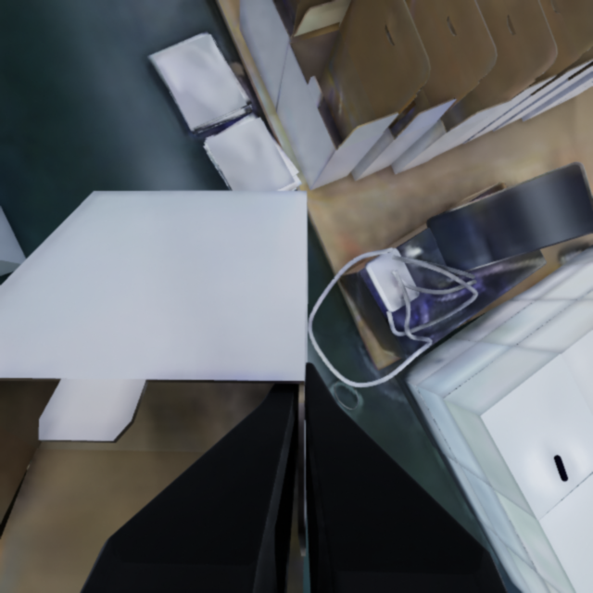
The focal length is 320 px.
> What is the direct line distance between the stacked white boxes located at (559, 299) and the closed white box located at (512, 449)?
Around 20.6 cm
> What is the direct line distance between the white cable located at (412, 261) and the surface at (443, 71)?
Around 17.1 cm
> What is the direct line distance between the surface at (197, 22) and the phone located at (546, 206)?
Around 44.7 cm
> What is the direct line distance between the surface at (82, 582) and the surface at (210, 129)?
Around 41.0 cm
> What is the direct line distance between the surface at (571, 335) and the surface at (287, 388)?
Around 34.7 cm
> whats closer to the camera the surface at (197, 22) or the closed white box located at (512, 449)
The closed white box located at (512, 449)
> What depth would a depth sensor at the camera report for the stacked white boxes located at (559, 299)?
Around 37.7 cm
